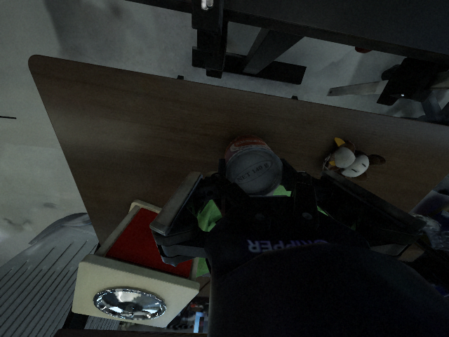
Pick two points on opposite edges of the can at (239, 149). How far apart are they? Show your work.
True size ≈ 4.9 cm
Edge pixels: (225, 154), (264, 142)
Apparent size = √((264 − 225)² + (154 − 142)²) = 41 px
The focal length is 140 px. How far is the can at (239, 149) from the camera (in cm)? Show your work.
Distance = focal length × true size / apparent size = 140 × 4.9 / 41 = 16.7 cm
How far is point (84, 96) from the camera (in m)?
0.174
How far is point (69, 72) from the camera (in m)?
0.163
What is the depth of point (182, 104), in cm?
18.0
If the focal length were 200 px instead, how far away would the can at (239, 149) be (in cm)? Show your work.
Distance = focal length × true size / apparent size = 200 × 4.9 / 41 = 23.9 cm
